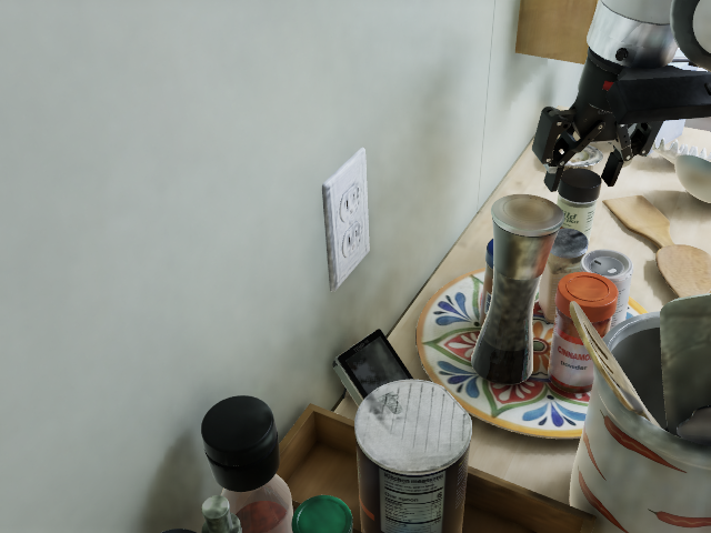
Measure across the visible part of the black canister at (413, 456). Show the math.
Real span ≈ 7.9 cm
Endpoints: (356, 456), (468, 456)
Span in pixels = 468 − 356 = 112 px
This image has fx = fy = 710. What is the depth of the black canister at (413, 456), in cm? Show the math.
Distance = focal length × real span / span in pixels = 710 × 7.9 / 112 = 50.1 cm
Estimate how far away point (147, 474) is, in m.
0.471
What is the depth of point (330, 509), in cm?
48.9
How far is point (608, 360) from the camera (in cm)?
46.9
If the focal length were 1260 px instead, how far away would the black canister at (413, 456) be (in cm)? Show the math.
Distance = focal length × real span / span in pixels = 1260 × 7.9 / 112 = 88.9 cm
